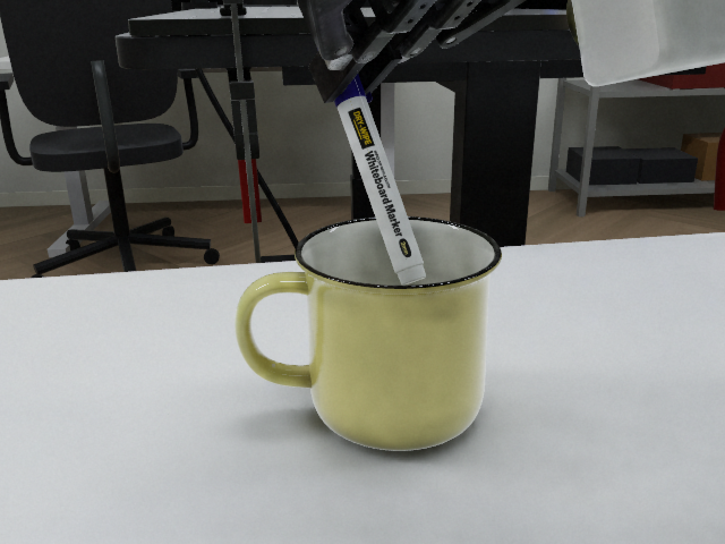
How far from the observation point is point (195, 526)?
0.884ft

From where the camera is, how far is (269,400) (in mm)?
353

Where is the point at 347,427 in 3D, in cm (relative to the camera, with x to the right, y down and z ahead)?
(-0.7, 7.3, 31.0)

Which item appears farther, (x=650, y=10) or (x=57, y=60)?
(x=57, y=60)

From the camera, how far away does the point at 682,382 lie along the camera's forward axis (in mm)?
363

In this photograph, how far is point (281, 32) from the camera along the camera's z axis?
0.552 m

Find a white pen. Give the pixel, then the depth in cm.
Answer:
(350,108), 32.3 cm

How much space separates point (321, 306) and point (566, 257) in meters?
0.302

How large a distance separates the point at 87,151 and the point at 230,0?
1729 mm

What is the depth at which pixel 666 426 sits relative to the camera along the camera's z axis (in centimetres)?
32.7

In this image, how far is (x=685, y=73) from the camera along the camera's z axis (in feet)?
2.182

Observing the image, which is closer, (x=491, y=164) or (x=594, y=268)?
(x=594, y=268)

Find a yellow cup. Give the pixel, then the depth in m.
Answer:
(391,356), 0.288 m

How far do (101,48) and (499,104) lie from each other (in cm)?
165.0

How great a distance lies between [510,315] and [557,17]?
288mm

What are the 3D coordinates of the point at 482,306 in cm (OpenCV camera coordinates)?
(5.4, 1.6, 30.1)

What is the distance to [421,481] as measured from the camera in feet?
0.960

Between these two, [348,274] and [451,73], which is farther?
[451,73]

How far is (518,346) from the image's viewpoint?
0.404 m
